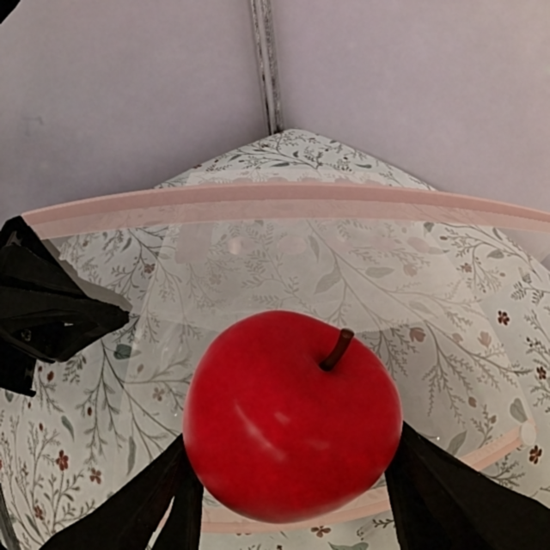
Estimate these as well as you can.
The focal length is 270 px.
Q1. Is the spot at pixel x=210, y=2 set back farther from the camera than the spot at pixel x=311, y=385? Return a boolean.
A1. true

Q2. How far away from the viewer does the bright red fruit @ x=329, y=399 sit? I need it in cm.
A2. 6.0

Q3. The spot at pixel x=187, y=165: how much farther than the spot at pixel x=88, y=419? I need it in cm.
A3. 32.2

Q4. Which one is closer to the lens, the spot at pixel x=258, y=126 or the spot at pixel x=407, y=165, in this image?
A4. spot at pixel x=407, y=165

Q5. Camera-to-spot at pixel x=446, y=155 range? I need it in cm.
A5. 30.7

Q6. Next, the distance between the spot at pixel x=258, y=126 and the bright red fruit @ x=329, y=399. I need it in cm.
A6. 61.4

